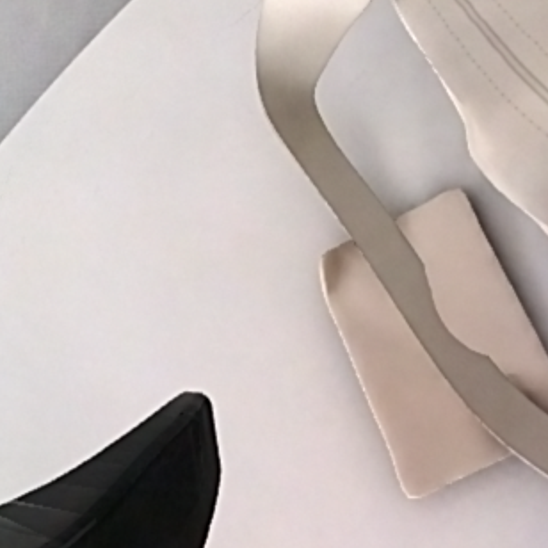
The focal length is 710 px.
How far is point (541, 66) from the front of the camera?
205 mm

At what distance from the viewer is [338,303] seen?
0.290 m

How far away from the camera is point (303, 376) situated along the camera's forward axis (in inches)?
12.37

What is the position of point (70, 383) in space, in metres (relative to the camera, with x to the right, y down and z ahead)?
(-0.117, 0.061, 0.391)

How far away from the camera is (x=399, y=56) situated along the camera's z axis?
33.3cm

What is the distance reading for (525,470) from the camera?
0.253 m

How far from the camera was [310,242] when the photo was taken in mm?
330

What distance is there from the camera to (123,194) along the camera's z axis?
15.99 inches

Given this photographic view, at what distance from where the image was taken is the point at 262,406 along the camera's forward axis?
0.321 metres

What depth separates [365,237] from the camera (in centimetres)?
29.0
